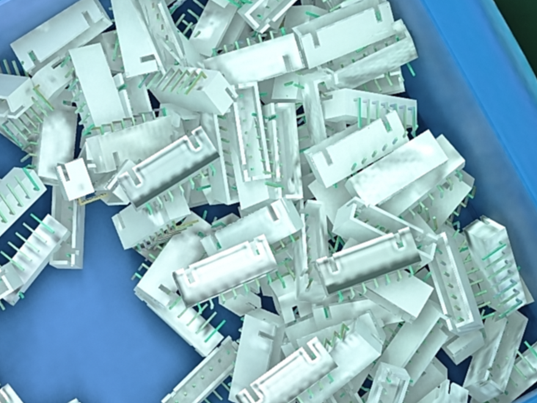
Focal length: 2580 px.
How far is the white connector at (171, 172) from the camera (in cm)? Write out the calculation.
Real span ~ 2.0 cm
Edge pixels: (128, 199), (214, 146)
Span in the image = sqrt((214 - 128)**2 + (199 - 146)**2) = 101 px
Depth = focal length * real span / span in the image = 2580 * 2.0 / 101 = 51.1 cm
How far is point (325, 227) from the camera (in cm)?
53.0
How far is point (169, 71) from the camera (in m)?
0.530
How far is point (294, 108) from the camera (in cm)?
53.1
